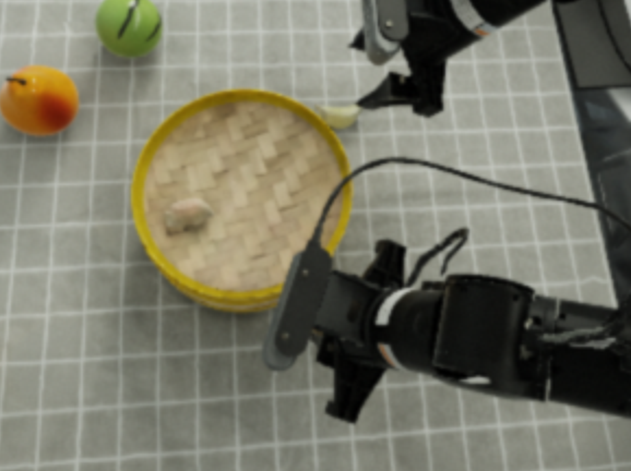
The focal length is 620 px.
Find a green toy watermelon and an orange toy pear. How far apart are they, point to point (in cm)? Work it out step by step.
Green toy watermelon: at (134, 33), depth ≈ 68.5 cm
Orange toy pear: at (27, 92), depth ≈ 62.6 cm
Gap across the image ≈ 11.6 cm
Depth gap = 68.5 - 62.6 = 5.9 cm
Distance = √(gap across the image² + depth gap²) = √(11.6² + 5.9²) = 13.0 cm
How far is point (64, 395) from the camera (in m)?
0.615
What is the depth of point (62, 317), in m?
0.639
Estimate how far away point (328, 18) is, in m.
0.784
